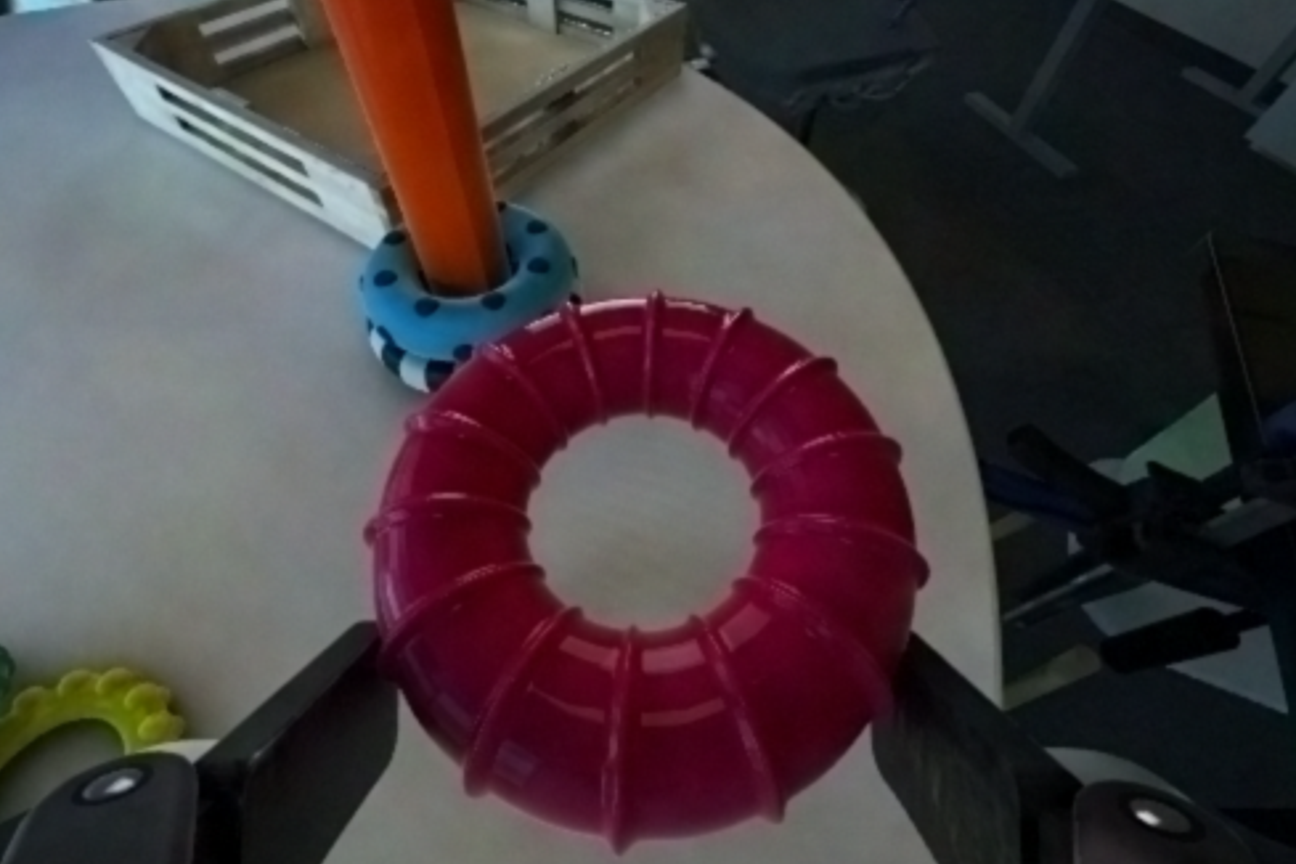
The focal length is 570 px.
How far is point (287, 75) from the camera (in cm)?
45.5
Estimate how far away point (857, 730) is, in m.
0.08
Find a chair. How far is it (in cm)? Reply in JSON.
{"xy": [825, 41], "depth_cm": 131.2}
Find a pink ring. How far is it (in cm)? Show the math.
Position in the image: (459, 579)
Endpoints: (588, 302), (697, 837)
Apparent size = √((697 - 588)² + (837 - 302)²) = 546 px
Physical size ≈ 8.4 cm
Depth = focal length × physical size / apparent size = 570 × 8.4 / 546 = 8.8 cm
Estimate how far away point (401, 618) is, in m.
0.08
